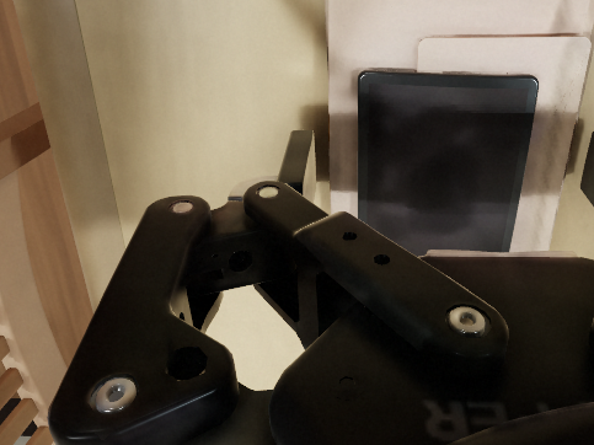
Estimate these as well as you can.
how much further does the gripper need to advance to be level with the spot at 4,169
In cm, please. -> 22.7 centimetres forward.
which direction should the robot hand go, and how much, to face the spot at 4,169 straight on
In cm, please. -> Roughly 33.7 centimetres left and 13.4 centimetres down.
